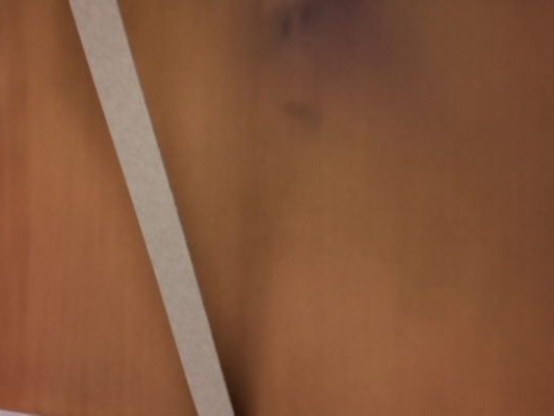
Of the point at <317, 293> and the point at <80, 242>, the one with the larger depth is the point at <80, 242>.
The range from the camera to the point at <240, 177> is 17.7 cm.
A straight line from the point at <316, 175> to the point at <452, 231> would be 3.6 cm long.
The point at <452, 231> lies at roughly 15.3 cm from the camera.
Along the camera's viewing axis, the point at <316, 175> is 16.6 cm out.
